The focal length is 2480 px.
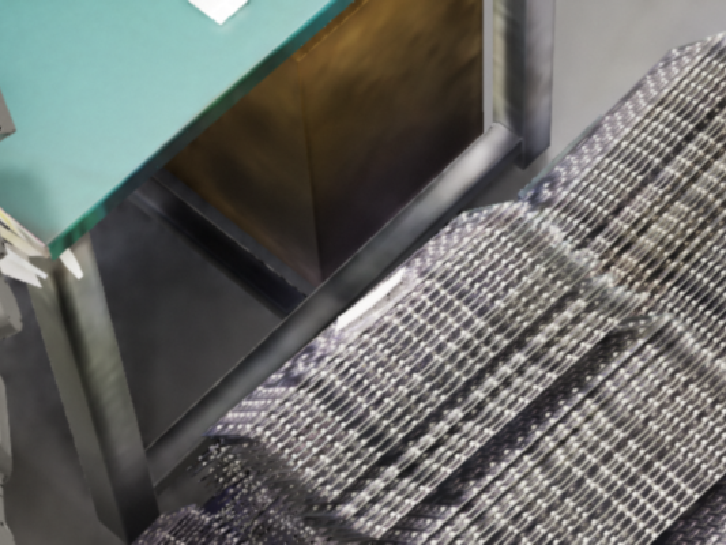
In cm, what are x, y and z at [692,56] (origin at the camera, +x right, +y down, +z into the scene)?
(36.5, -23.9, 273.7)

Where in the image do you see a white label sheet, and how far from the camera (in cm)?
[211, 8], 234.5 cm

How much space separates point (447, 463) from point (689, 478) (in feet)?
0.747

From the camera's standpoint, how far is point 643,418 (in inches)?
94.31

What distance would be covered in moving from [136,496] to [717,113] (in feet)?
2.580

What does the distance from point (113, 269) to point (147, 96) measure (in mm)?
831

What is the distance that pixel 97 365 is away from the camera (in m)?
2.569

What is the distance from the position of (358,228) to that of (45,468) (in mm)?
477

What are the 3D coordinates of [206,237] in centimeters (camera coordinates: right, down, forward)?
(-19.2, -4.3, 303.6)

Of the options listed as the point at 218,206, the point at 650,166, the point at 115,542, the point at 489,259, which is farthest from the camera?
the point at 218,206

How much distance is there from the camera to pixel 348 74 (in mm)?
2767

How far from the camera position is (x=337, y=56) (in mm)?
2722

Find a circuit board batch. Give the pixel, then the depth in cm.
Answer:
(405,403), 237.5 cm

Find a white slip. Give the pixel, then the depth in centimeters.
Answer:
[371,299], 248.4 centimeters

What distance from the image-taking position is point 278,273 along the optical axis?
309.2 cm

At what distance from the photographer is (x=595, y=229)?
2640mm

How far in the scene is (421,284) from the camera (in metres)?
2.453

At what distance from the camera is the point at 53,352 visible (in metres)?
2.563

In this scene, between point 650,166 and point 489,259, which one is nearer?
point 489,259

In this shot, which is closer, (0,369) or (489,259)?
(489,259)
